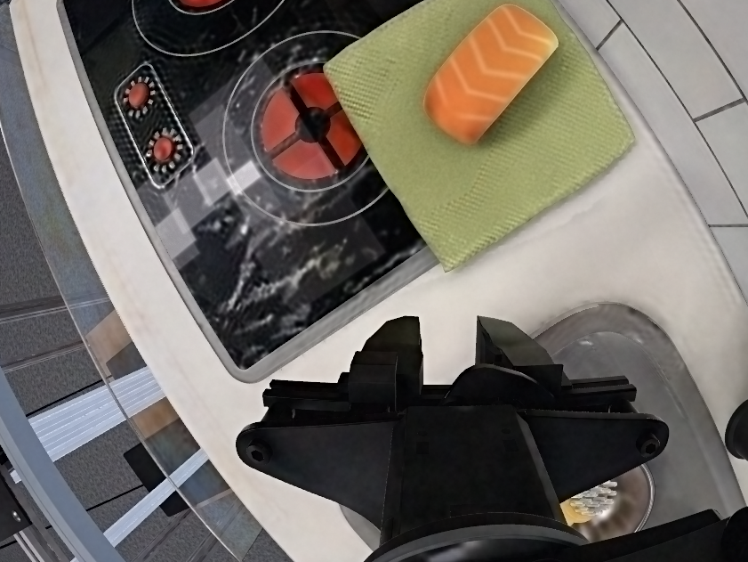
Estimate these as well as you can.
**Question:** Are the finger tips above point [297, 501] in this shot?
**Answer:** yes

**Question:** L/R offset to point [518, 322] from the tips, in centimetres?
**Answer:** right by 3.4 cm

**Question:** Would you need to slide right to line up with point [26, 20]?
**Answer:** no

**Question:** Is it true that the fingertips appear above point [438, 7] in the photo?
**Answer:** no

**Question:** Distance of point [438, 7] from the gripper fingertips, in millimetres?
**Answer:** approximately 145 mm

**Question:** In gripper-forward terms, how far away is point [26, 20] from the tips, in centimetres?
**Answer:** approximately 8.1 cm

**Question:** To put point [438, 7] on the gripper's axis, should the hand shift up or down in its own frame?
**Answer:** up

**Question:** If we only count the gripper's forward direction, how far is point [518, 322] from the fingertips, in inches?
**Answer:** approximately 1.7 in

